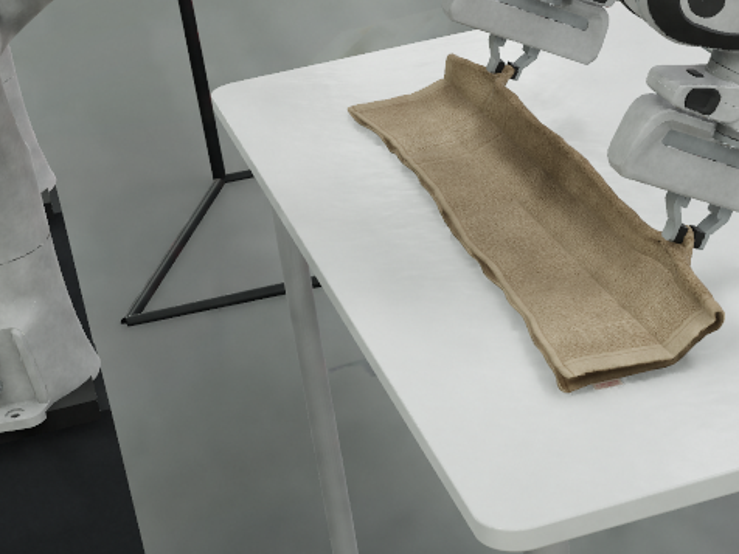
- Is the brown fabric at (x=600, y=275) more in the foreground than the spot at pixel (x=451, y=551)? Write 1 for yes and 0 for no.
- 1
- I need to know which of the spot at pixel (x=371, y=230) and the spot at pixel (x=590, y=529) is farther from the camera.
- The spot at pixel (x=371, y=230)
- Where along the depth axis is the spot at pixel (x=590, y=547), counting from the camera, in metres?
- 2.63 m
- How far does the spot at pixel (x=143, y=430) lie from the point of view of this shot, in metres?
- 3.20 m
